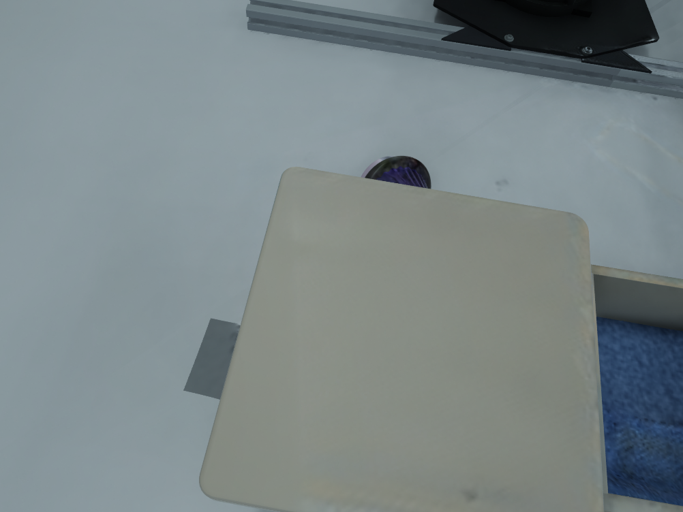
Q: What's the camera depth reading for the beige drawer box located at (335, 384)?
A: 216 mm.
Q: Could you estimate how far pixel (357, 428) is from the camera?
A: 209 mm.
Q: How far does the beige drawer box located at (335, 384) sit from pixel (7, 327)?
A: 223 mm.
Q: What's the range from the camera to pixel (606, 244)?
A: 384 mm.
